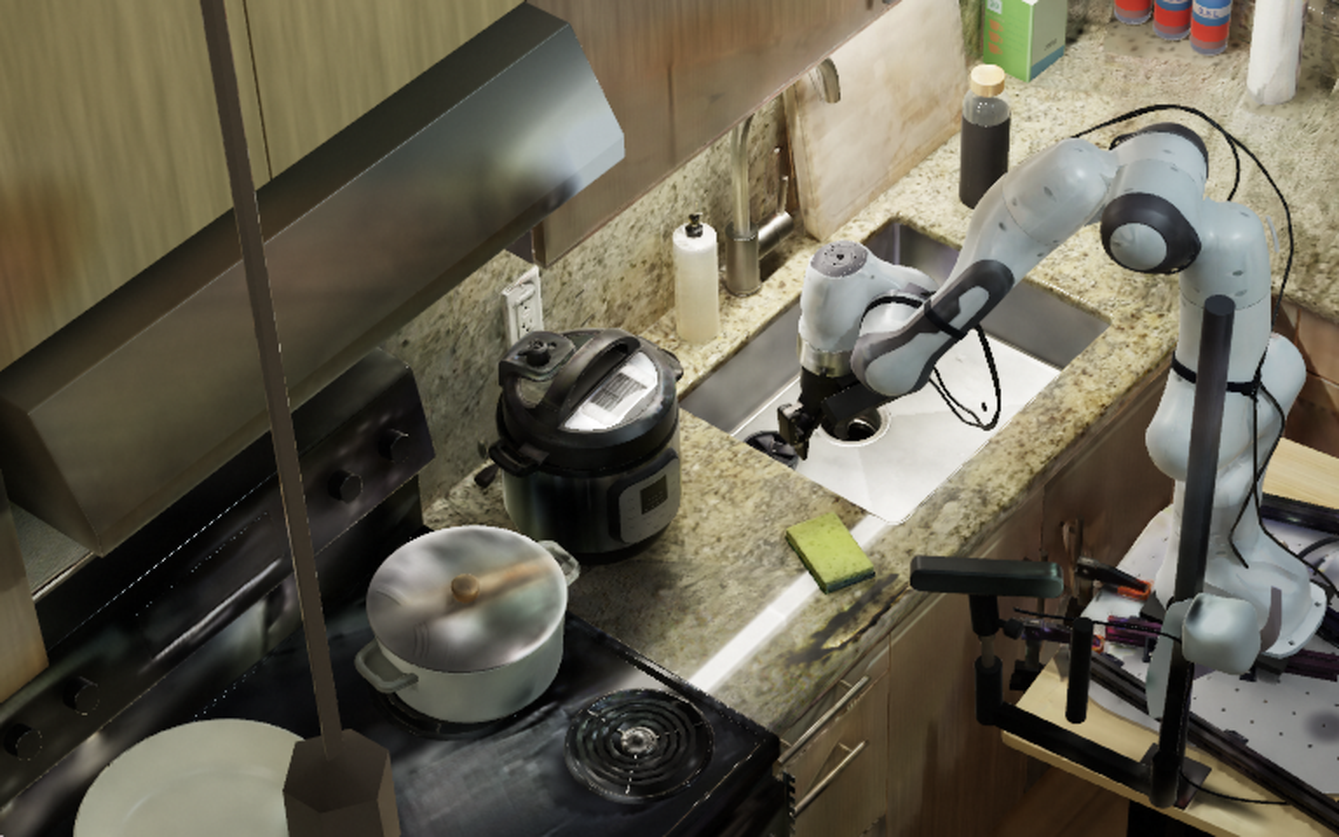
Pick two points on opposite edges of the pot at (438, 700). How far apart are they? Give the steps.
True span ≈ 23.5 cm
Edge pixels: (373, 686), (559, 663)
Span in the image = √((559 − 373)² + (686 − 663)²) = 187 px
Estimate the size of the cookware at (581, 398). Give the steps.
True span ≈ 22.3 cm
Edge pixels: (502, 398), (676, 398)
Span in the image = 676 − 502 = 174 px
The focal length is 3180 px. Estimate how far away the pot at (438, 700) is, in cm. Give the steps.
Depth = focal length × true span / span in the image = 3180 × 23.5 / 187 = 399.6 cm
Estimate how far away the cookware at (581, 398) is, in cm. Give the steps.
Depth = focal length × true span / span in the image = 3180 × 22.3 / 174 = 407.6 cm
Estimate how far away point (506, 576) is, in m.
3.916
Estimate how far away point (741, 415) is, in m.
4.585
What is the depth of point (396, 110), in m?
3.317
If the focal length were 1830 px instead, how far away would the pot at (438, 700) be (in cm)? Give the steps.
Depth = focal length × true span / span in the image = 1830 × 23.5 / 187 = 230.0 cm
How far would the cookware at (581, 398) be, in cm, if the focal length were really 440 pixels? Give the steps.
Depth = focal length × true span / span in the image = 440 × 22.3 / 174 = 56.4 cm
